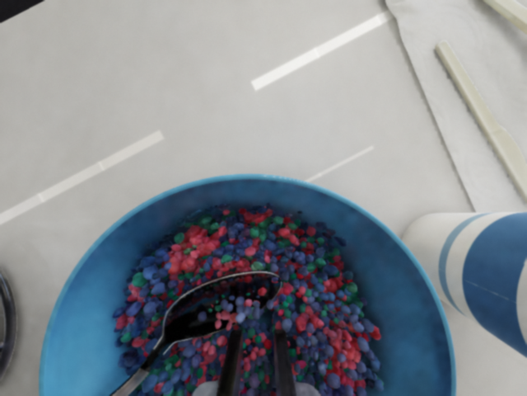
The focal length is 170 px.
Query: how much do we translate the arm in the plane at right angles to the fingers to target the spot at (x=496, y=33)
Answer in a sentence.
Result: To center the spot at (x=496, y=33) on the tool axis, the gripper moves 19.1 cm to the right and 21.8 cm up.
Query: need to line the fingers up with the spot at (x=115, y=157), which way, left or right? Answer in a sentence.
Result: The lateral correction needed for the spot at (x=115, y=157) is to the left.
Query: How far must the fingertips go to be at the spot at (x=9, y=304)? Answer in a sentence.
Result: Right now, the spot at (x=9, y=304) is 19.3 cm from the gripper tips.
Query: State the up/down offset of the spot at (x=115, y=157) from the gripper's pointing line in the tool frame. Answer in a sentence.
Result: In the end effector frame, the vertical misalignment between the approach axis and the spot at (x=115, y=157) is 11.9 cm up.
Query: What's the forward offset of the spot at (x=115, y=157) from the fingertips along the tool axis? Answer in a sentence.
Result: For the fingertips to be even with the spot at (x=115, y=157), the arm must advance 4.3 cm.
